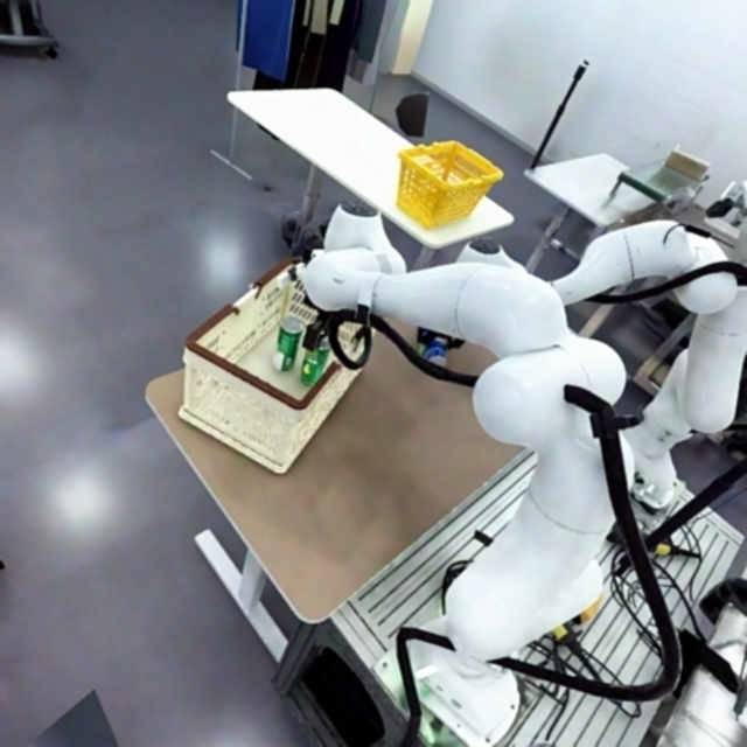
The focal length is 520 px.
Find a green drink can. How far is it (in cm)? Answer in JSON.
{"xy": [288, 337], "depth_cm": 113.2}
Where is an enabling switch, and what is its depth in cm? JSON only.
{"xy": [563, 632], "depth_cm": 106.5}
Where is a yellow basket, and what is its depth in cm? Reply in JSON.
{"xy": [437, 202], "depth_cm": 177.8}
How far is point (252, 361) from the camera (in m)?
1.211
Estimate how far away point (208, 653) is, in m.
1.573
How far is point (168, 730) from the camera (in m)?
1.424
